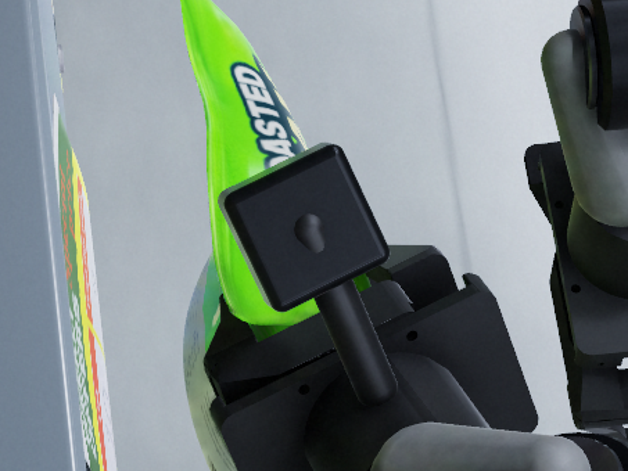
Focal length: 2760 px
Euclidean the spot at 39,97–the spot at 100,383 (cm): 41.2
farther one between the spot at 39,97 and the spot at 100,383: spot at 100,383
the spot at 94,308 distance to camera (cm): 79.7
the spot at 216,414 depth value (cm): 91.0
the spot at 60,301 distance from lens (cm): 36.2
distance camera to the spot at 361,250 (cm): 87.0
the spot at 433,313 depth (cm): 91.3
